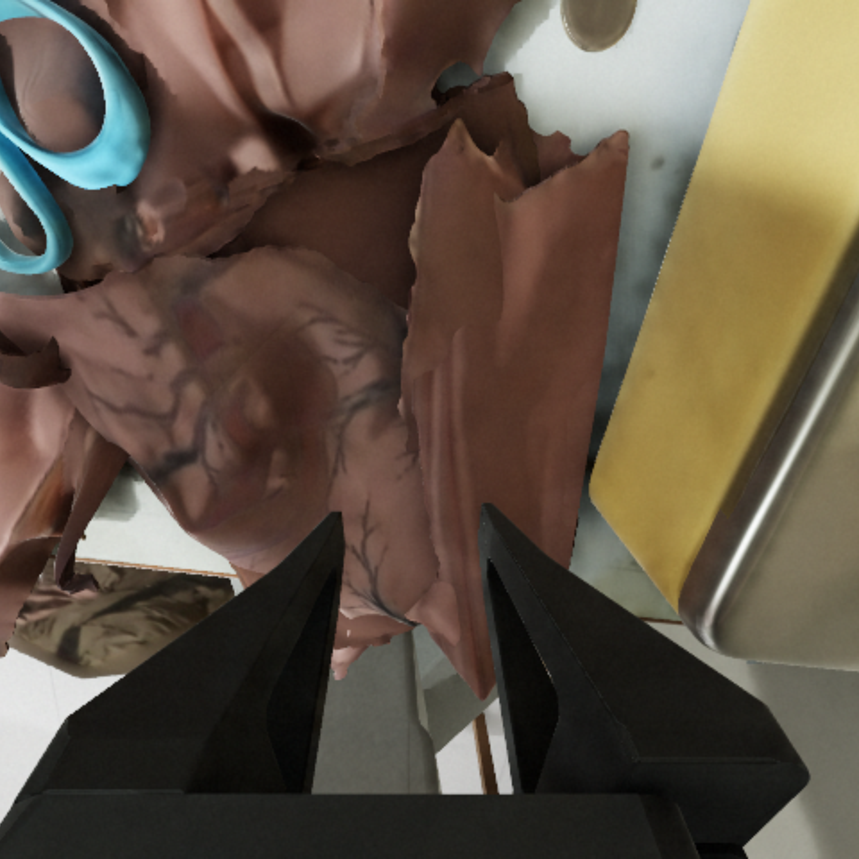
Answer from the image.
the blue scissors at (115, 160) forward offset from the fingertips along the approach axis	5.5 cm
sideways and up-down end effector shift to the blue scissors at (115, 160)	8.5 cm to the left, then 8.9 cm up
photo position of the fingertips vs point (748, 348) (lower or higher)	lower
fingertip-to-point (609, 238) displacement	7.2 cm to the right, then 6.5 cm up, then 7.8 cm forward
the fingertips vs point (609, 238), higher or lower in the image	lower
